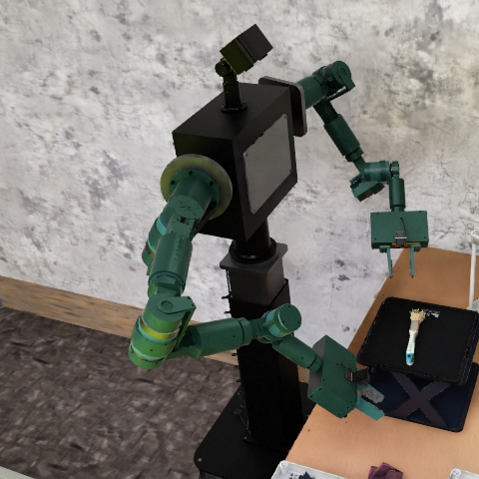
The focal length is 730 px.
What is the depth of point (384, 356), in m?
1.780
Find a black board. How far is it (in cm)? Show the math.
Pixel: (455, 332)
Opposite edges: (372, 328), (470, 349)
Span in pixels = √((470 − 372)² + (349 − 328)²) = 100 px
Actual span ≈ 25.1 cm
Depth = focal length × actual span / span in pixels = 730 × 25.1 / 100 = 183.2 cm
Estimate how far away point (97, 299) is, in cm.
341.1
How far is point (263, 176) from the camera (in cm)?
184.0
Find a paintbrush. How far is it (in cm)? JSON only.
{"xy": [409, 360], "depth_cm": 175.1}
